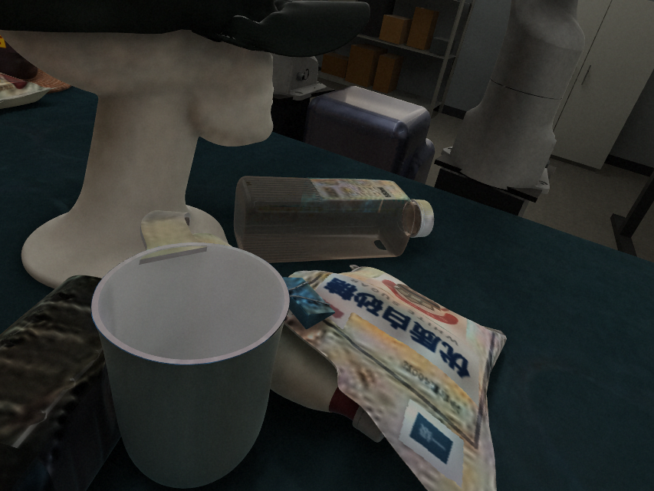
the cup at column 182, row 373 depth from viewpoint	17 centimeters.
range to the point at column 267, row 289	22 centimeters.
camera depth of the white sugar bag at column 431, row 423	22 centimeters.
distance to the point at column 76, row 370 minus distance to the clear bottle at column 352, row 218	-19 centimeters.
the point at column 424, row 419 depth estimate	22 centimeters.
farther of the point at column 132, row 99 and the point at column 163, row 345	The point at column 132, row 99.
